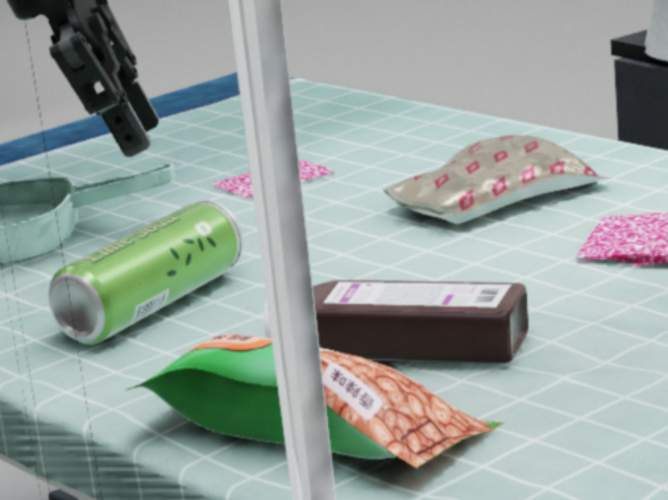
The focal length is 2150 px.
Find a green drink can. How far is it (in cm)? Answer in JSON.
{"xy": [191, 250], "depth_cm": 146.0}
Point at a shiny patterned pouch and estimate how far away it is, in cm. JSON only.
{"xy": [471, 186], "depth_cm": 157.2}
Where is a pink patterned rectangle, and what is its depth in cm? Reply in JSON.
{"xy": [637, 236], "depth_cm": 149.3}
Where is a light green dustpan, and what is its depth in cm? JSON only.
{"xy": [23, 212], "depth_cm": 170.2}
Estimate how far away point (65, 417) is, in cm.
131.2
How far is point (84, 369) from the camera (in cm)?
137.9
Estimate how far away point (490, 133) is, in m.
1.790
